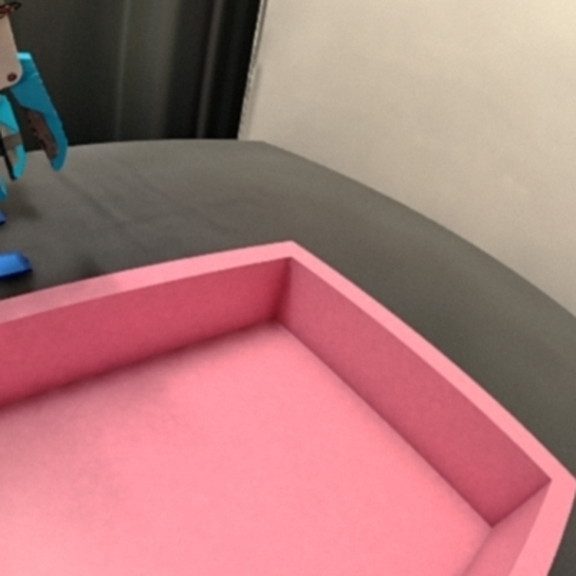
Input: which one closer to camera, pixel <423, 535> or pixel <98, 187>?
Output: Pixel <423, 535>.
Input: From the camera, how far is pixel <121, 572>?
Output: 13.7 cm.
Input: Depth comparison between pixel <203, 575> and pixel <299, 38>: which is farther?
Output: Pixel <299, 38>.
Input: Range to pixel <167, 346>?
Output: 27.4 cm.
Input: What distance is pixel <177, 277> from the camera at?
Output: 24.8 cm.
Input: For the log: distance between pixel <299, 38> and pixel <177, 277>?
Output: 97.8 cm.
